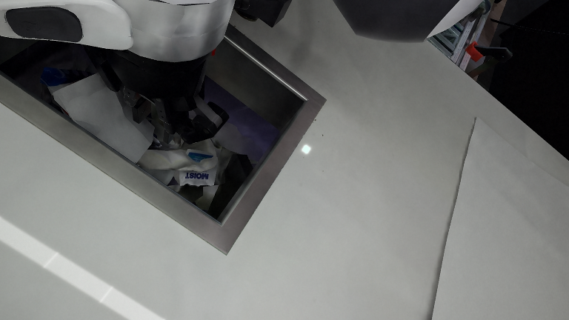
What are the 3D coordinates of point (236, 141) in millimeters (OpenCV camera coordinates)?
(-93, -37, 599)

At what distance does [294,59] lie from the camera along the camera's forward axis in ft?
1.087

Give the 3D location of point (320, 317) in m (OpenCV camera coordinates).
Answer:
(0.029, 0.129, 0.251)

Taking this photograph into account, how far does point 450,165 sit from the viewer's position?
1.210ft

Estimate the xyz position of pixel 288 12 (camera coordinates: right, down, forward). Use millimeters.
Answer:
(5, -169, 351)

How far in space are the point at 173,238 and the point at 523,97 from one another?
2050 mm

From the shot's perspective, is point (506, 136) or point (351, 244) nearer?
point (351, 244)

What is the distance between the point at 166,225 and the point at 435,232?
268 millimetres

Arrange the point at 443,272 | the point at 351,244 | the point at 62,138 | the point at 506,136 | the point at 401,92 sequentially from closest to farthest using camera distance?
the point at 62,138
the point at 351,244
the point at 443,272
the point at 401,92
the point at 506,136

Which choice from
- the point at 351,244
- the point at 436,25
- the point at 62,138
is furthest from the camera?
the point at 351,244

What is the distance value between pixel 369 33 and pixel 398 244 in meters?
0.216

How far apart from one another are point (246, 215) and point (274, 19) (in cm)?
15.9

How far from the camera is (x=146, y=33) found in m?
0.163

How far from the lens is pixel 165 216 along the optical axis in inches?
9.16

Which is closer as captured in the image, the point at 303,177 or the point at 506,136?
the point at 303,177

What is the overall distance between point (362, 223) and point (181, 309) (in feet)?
0.569

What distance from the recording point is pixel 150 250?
0.222 meters

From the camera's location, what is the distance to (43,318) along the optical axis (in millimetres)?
188

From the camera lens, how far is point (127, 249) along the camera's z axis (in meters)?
0.216

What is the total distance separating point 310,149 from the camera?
0.989ft

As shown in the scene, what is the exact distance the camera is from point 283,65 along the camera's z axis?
0.323 meters

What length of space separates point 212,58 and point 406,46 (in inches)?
10.14

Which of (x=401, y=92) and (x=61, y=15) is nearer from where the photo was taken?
(x=61, y=15)
